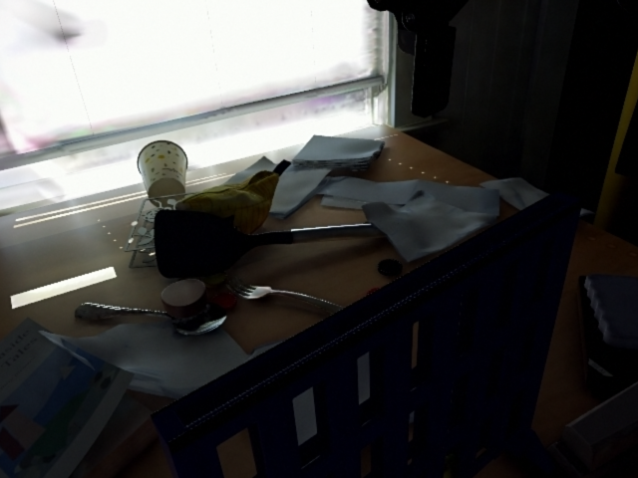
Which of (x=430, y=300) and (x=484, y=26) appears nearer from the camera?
(x=430, y=300)

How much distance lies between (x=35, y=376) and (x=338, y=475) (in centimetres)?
36.2

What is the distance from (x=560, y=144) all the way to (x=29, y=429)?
5.151 ft

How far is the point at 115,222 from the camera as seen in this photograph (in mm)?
841

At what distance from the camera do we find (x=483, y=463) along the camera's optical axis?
373 millimetres

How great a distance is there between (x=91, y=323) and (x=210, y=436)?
49.7 cm

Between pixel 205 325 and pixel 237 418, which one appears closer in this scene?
pixel 237 418

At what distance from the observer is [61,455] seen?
416 millimetres

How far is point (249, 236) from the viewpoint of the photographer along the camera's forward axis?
0.670m

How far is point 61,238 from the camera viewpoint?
807mm

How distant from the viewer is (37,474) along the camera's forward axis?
1.345 feet

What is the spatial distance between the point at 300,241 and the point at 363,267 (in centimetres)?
9.2

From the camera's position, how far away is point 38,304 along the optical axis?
661 millimetres

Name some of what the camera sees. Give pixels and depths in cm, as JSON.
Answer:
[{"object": "reddish-brown disc", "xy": [192, 291], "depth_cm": 60.6}, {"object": "flat paper sheet", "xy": [399, 195], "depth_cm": 83.8}, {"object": "yellow pouch", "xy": [222, 200], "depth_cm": 67.8}, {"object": "spatula", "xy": [185, 238], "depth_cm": 67.3}, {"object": "crumpled napkin", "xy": [441, 226], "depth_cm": 73.5}, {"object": "grey scalloped block", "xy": [622, 301], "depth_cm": 52.4}]

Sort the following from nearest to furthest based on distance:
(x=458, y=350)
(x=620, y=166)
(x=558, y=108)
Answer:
1. (x=620, y=166)
2. (x=458, y=350)
3. (x=558, y=108)

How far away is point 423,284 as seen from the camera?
0.827 feet

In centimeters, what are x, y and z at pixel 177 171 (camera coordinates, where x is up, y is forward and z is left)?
(11.3, 86.0, 23.7)

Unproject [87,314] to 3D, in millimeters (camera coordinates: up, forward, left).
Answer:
(-93, 628, 285)
